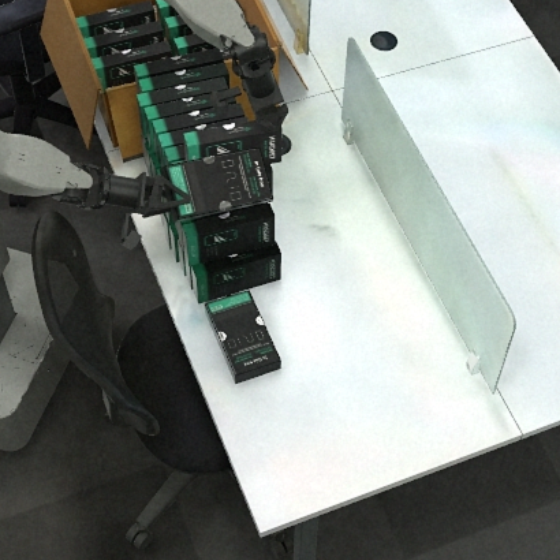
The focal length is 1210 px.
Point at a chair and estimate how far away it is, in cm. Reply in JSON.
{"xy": [150, 344], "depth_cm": 296.2}
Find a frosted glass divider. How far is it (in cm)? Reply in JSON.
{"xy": [374, 142], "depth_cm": 289.3}
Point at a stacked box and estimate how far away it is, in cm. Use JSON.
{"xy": [226, 280], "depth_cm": 271.6}
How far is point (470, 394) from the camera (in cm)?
266.4
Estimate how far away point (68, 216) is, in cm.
375.9
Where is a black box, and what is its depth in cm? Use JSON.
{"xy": [234, 176], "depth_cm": 234.9}
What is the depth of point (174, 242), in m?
2.749
